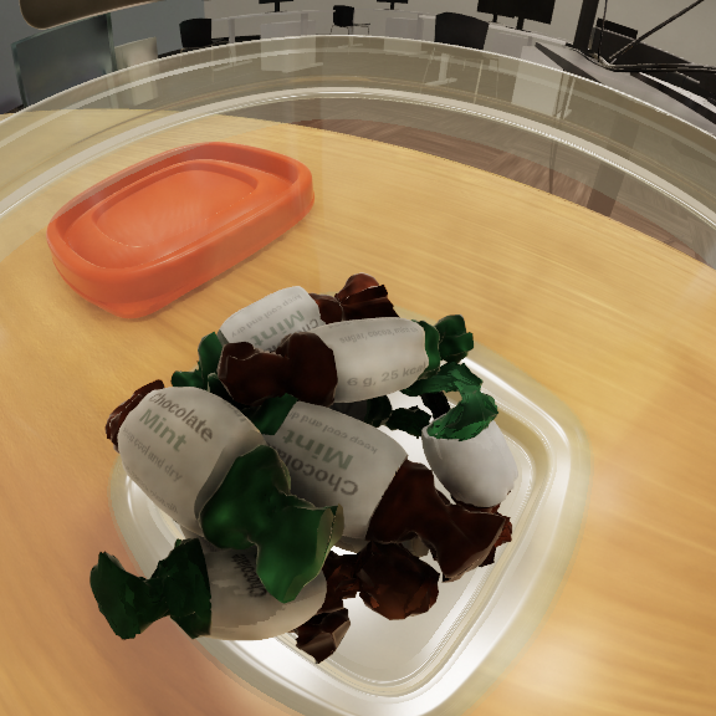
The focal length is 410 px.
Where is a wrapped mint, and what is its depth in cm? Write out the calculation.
Location: (354, 354)
Endpoints: (339, 322), (354, 401)
Apparent size = sqrt((354 - 339)^2 + (401 - 322)^2) = 80 px
True size ≈ 1.4 cm
Distance = focal length * true size / apparent size = 410 * 1.4 / 80 = 7.2 cm
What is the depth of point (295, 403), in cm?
6.5
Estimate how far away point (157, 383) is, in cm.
6.8
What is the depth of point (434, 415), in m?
0.090
